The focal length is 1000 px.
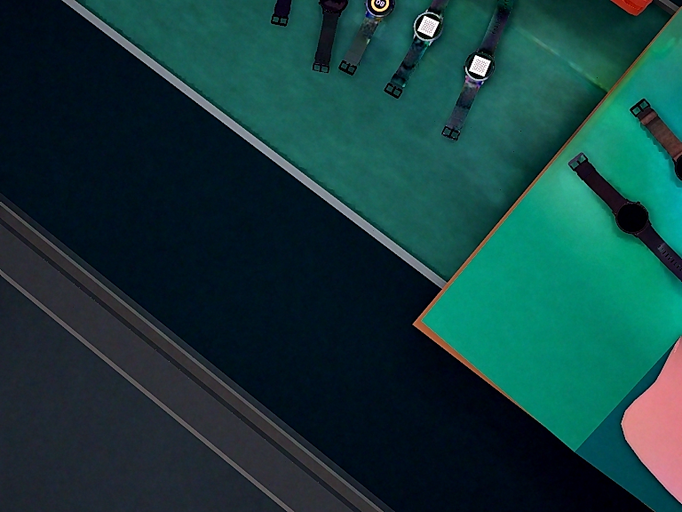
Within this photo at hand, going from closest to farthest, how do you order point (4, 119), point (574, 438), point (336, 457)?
point (574, 438)
point (336, 457)
point (4, 119)

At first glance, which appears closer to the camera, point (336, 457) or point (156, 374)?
point (156, 374)

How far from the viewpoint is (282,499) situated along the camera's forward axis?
2.450ft

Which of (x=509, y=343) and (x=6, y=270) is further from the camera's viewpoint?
(x=509, y=343)

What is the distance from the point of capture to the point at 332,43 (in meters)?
1.504

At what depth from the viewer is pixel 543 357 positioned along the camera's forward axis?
136.5 centimetres

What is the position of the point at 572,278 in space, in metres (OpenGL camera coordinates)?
(0.317, -0.031, -1.369)

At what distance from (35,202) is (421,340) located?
0.624 meters

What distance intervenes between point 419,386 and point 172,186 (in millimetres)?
474

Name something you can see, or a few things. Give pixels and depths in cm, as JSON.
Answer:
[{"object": "green board", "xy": [552, 326], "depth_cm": 136.7}, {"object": "smartwatch", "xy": [432, 19], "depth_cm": 148.6}, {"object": "black watch", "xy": [642, 228], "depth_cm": 135.3}]

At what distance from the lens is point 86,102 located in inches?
60.38

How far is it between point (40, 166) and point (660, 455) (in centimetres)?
99.4

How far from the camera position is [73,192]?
1.523 metres

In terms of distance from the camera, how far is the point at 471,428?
1.421 m

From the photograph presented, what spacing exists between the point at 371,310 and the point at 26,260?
731 mm

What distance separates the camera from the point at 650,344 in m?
1.349

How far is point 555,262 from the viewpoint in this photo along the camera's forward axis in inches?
54.10

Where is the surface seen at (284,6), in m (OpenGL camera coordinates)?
(-0.086, 0.381, -1.526)
